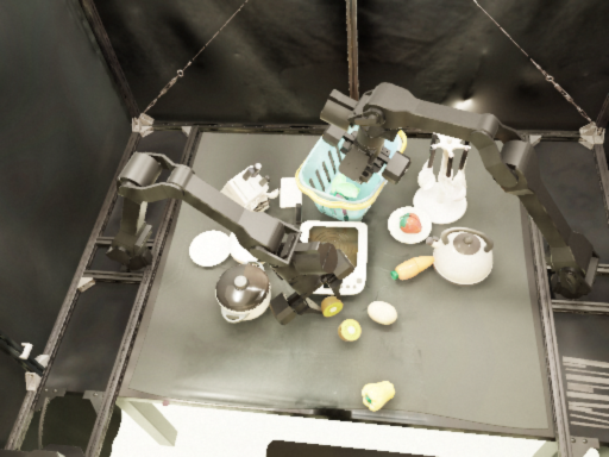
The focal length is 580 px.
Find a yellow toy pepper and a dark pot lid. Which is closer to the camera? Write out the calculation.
Yellow toy pepper: pixel (385, 389), depth ≈ 108.4 cm
Dark pot lid: pixel (246, 282), depth ≈ 119.7 cm
Comparison: 108.4 < 119.7
Closer to the camera: yellow toy pepper
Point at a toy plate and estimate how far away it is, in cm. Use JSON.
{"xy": [213, 249], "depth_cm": 134.9}
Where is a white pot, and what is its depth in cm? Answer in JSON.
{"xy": [237, 314], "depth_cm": 119.2}
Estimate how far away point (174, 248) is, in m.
1.363
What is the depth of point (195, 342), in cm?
121.8
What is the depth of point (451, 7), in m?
1.208
